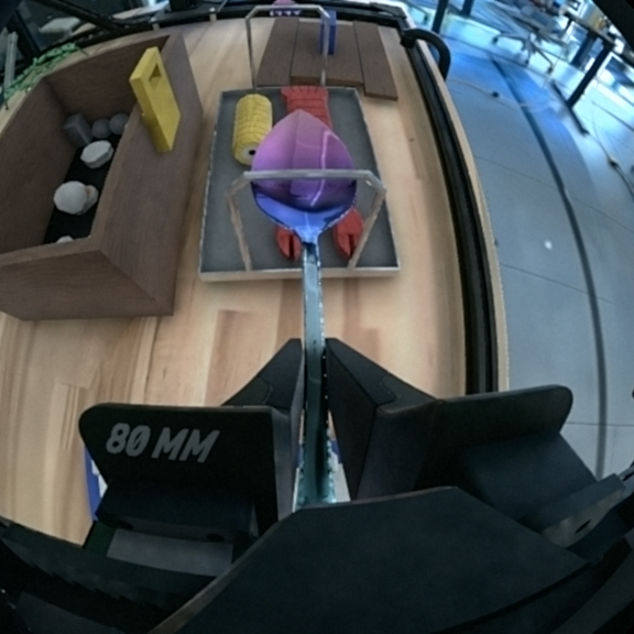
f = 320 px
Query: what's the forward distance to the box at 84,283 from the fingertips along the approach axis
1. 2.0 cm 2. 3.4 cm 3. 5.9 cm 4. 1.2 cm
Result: 3.
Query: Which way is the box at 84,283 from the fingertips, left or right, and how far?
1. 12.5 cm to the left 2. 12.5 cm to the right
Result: 1.
